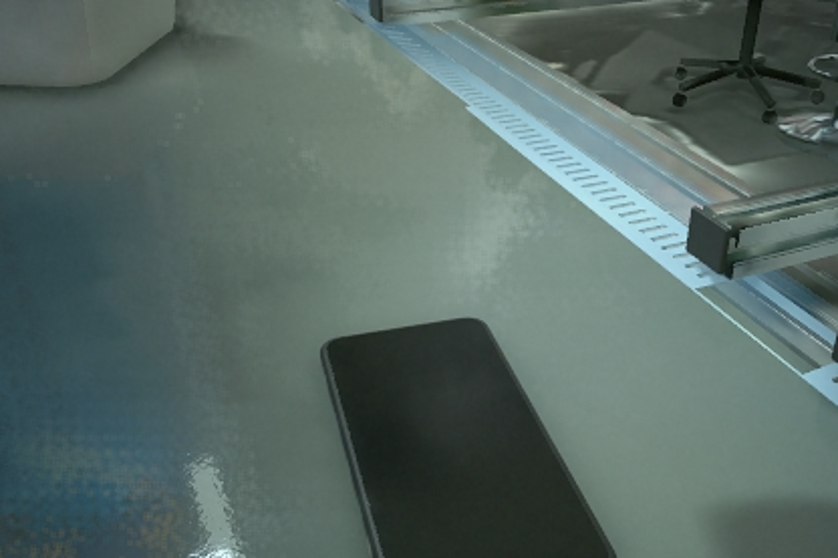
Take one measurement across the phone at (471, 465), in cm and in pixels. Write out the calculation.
Real size ≈ 7.5 cm
Endpoints: (354, 496), (553, 444)
Size in pixels = √((553 - 354)² + (496 - 444)²) = 206 px
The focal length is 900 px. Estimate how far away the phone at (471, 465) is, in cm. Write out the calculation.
Distance = focal length × real size / size in pixels = 900 × 7.5 / 206 = 32.8 cm
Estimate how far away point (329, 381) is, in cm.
36.6
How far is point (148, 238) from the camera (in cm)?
48.7
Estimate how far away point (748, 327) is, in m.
0.426
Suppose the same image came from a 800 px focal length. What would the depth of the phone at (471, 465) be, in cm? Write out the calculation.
Distance = focal length × real size / size in pixels = 800 × 7.5 / 206 = 29.1 cm
